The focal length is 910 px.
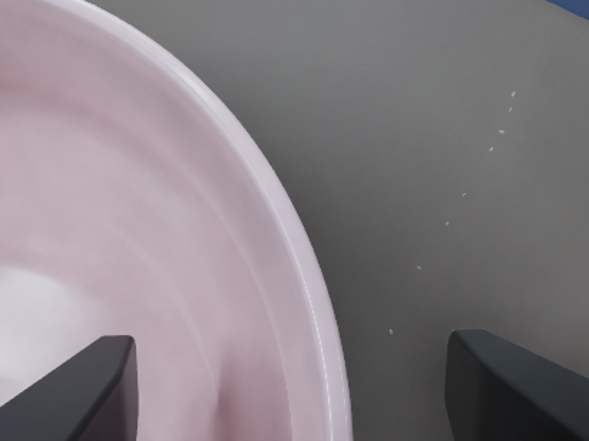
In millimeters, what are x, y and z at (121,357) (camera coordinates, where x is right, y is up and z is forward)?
(-19, -15, 99)

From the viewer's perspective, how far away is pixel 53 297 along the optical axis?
0.479ft

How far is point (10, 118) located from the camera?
13.2 centimetres

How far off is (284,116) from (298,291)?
2.94 inches

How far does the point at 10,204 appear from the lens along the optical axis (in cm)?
14.4

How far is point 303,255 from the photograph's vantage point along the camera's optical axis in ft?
0.307

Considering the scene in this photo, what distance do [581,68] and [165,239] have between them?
8.1cm

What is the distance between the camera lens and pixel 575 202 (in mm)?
155

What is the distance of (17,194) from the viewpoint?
0.142 m

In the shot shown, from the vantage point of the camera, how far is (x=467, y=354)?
0.341ft

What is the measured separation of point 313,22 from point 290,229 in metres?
0.084

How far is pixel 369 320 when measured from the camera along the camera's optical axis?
150 millimetres

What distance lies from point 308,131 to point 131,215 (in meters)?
0.041

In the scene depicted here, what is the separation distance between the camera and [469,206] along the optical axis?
15.6 cm

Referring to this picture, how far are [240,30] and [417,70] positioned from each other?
0.034m

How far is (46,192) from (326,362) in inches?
2.69

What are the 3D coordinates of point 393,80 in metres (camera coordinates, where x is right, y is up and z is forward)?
(0.018, 0.025, 0.164)

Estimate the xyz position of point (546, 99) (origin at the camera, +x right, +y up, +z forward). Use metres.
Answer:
(0.043, 0.021, 0.161)
